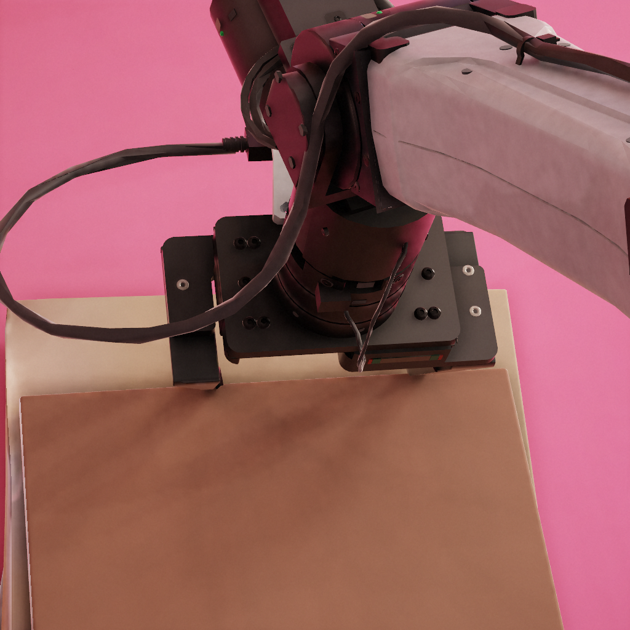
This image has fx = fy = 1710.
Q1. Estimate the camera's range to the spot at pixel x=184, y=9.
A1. Around 970 millimetres

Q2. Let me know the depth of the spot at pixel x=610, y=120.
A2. Around 458 millimetres

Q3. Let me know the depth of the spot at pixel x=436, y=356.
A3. Around 746 millimetres

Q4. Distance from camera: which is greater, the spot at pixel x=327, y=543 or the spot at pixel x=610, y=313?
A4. The spot at pixel x=610, y=313

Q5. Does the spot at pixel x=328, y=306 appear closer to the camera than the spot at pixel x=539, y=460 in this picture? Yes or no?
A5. Yes

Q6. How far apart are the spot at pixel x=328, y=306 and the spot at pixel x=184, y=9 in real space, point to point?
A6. Around 337 millimetres

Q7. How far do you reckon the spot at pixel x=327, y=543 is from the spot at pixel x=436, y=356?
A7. Around 103 millimetres

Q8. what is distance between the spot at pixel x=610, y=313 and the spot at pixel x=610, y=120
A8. Around 469 millimetres

